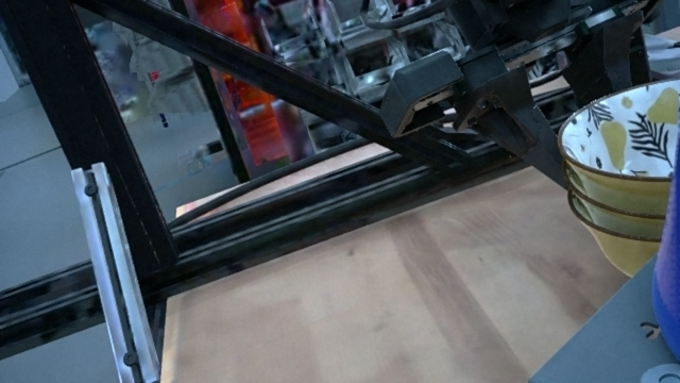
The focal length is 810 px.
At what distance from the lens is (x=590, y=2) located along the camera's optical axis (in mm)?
466

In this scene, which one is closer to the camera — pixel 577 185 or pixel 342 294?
pixel 577 185

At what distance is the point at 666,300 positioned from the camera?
0.482 feet

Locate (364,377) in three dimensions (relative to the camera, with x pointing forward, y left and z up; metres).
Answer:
(0.407, -0.013, -0.093)

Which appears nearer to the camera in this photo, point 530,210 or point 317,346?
point 317,346

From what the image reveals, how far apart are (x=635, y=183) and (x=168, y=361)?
29.2 centimetres

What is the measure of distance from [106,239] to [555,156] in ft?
0.899

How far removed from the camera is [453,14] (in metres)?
0.464

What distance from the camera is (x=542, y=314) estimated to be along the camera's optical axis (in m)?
0.409

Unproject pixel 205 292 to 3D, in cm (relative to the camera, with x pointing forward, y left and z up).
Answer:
(55.6, 9.2, -6.9)

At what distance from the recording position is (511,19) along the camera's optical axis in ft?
1.405

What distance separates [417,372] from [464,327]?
40mm

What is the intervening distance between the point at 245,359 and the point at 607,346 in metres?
0.329

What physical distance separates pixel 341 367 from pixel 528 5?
21.5 cm

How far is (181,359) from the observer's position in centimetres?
48.2

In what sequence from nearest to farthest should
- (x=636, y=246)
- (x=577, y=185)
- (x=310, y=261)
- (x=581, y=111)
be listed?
1. (x=636, y=246)
2. (x=577, y=185)
3. (x=581, y=111)
4. (x=310, y=261)

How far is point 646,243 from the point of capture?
0.337 m

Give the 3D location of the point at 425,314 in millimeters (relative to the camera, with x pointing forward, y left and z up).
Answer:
(443, -47, -67)

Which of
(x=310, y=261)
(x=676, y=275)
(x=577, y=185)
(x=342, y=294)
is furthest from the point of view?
(x=310, y=261)

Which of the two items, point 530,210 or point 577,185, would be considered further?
point 530,210

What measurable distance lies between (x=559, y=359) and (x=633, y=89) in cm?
29.5

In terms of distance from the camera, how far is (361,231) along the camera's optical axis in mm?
567

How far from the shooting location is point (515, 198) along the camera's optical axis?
21.21 inches
